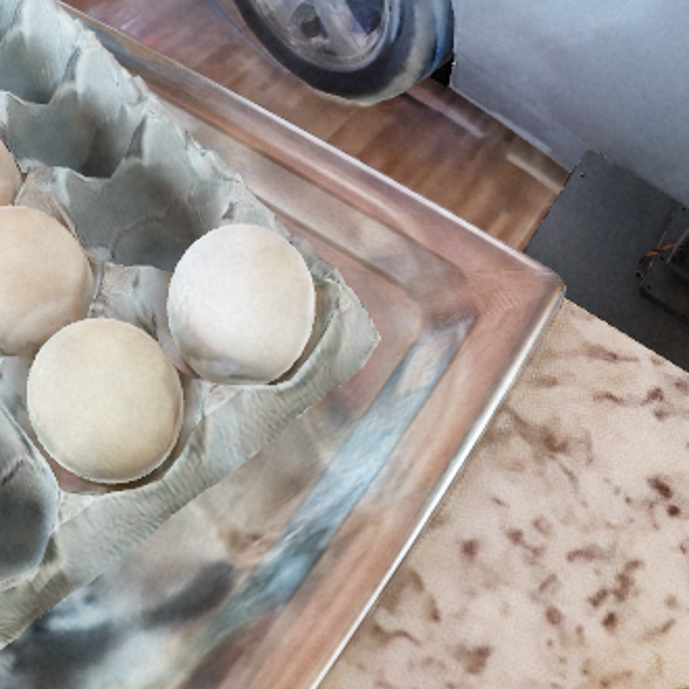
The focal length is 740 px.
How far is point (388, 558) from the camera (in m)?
0.213
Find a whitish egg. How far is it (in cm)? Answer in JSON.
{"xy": [246, 302], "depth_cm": 19.0}
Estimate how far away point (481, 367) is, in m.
0.250
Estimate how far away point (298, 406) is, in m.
0.210
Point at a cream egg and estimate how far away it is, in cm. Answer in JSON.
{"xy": [103, 390], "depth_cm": 17.1}
